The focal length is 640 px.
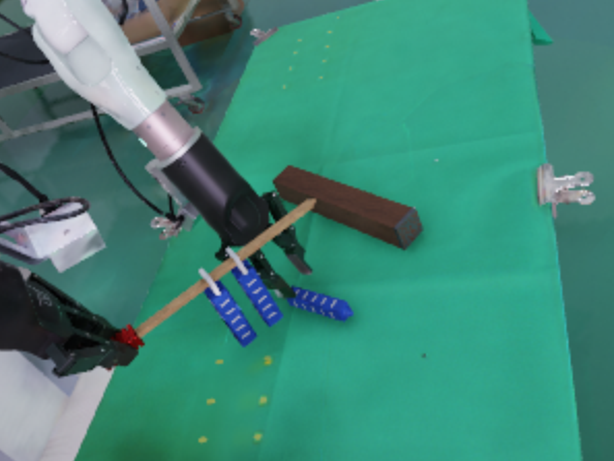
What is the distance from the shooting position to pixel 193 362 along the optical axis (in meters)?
0.89

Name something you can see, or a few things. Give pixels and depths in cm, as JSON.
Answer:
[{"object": "silver binder clip", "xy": [557, 193], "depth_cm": 91.0}, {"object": "blue block", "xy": [309, 304], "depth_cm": 86.3}]

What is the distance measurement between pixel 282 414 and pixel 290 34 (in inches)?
38.86

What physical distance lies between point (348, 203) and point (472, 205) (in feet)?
0.55

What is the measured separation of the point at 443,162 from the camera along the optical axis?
1.00 metres

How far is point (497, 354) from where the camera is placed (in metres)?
0.75

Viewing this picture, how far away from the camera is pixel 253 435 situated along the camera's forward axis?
30.56 inches

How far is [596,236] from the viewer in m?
1.66

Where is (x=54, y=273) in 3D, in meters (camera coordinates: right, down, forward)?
(-0.954, 0.166, 2.337)

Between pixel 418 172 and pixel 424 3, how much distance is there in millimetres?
542

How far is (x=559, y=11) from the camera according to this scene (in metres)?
2.38

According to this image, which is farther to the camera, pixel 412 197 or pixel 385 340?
pixel 412 197

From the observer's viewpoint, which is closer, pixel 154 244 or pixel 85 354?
pixel 85 354

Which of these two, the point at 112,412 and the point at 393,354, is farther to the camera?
the point at 112,412

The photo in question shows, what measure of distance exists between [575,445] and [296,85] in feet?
2.86

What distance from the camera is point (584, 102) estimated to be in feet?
6.57

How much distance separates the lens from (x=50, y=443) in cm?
134.1

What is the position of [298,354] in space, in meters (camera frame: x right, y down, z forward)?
(-0.012, 0.158, 0.836)
